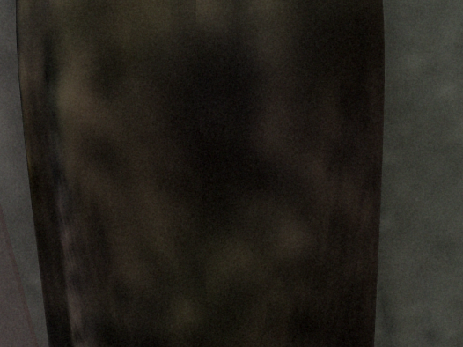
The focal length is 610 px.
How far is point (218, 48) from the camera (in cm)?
7.8
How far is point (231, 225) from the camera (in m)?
0.08
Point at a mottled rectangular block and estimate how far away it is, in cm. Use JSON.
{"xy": [229, 20], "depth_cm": 7.7}
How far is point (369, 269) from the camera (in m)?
0.09
